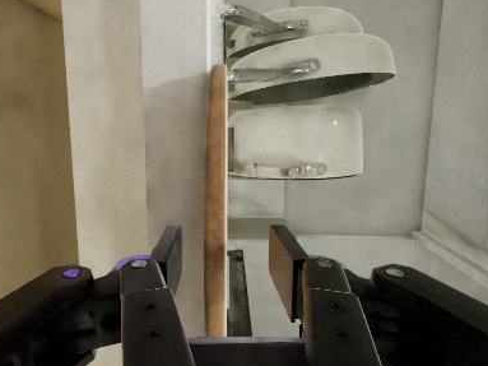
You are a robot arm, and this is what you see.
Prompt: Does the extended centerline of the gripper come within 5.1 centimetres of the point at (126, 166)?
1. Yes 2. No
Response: 2. No

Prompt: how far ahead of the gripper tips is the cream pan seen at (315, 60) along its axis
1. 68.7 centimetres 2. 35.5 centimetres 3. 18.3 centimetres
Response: 2. 35.5 centimetres

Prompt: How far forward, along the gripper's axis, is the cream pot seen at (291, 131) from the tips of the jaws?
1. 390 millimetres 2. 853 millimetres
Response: 1. 390 millimetres

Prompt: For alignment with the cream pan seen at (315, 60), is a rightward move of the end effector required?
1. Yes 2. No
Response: 1. Yes

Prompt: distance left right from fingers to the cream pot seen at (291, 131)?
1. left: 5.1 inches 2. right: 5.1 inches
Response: 2. right: 5.1 inches

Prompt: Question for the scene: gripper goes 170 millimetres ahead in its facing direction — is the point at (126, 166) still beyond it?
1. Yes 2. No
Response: 2. No

